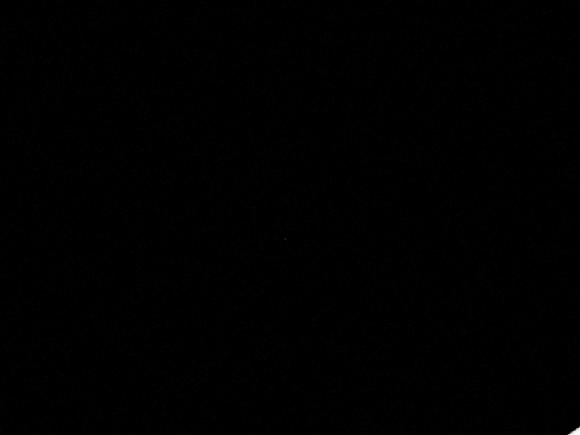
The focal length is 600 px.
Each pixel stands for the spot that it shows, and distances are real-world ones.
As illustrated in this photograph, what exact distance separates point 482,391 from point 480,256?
1.277 ft

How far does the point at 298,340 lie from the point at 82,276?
583 millimetres

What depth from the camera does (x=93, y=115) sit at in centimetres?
138.2

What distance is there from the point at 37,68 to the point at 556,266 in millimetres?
1322

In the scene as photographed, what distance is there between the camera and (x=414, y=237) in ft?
4.848

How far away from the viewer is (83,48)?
1.334 metres

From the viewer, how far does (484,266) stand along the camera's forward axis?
1.501 m

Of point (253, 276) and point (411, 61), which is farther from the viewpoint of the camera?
point (253, 276)

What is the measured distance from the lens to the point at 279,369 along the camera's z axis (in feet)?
5.248

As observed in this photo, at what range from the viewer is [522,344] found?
1.571 m

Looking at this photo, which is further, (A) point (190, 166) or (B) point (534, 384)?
(B) point (534, 384)

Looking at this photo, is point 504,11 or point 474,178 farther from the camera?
point 474,178

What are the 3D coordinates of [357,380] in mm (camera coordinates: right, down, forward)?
(178, 435, 1609)

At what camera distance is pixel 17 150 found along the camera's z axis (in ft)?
4.624

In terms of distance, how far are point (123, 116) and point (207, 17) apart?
29.9cm

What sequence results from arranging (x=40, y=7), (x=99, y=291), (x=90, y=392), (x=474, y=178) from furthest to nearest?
(x=90, y=392)
(x=99, y=291)
(x=474, y=178)
(x=40, y=7)

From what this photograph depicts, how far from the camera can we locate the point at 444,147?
1406mm

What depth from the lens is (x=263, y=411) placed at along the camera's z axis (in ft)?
5.388

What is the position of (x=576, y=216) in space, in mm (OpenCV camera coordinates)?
(681, -2, 1459)

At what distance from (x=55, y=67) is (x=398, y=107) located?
2.582ft

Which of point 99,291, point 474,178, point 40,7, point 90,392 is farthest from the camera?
point 90,392

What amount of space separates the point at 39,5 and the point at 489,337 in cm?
134.4

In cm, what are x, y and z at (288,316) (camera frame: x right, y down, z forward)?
(-0.3, 25.6, 154.9)
